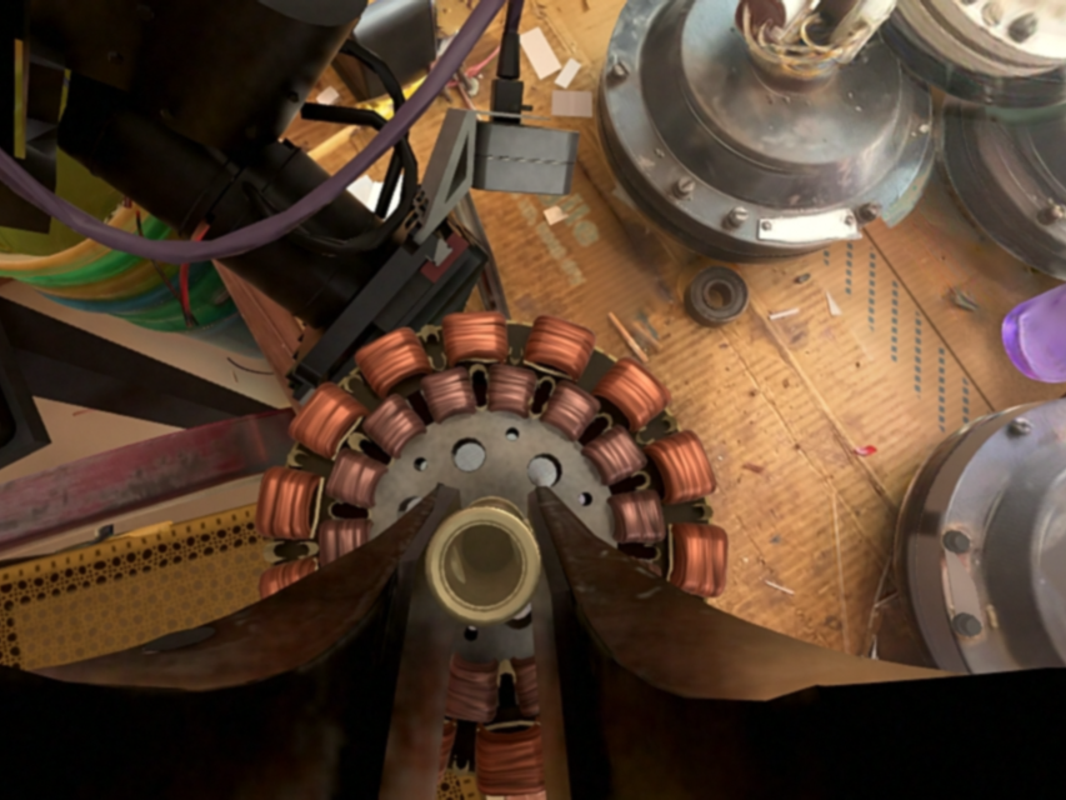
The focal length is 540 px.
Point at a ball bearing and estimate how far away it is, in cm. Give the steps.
Location: (692, 299)
Edge pixels: (693, 319), (738, 275)
Size in the image = √((738 − 693)² + (319 − 275)²) = 63 px
Physical size ≈ 3.7 cm
Depth = focal length × physical size / size in the image = 540 × 3.7 / 63 = 31.7 cm
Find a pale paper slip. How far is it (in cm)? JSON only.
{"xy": [537, 45], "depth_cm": 35.7}
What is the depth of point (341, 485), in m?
0.144
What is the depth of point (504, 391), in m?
0.150
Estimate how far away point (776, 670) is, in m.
0.033
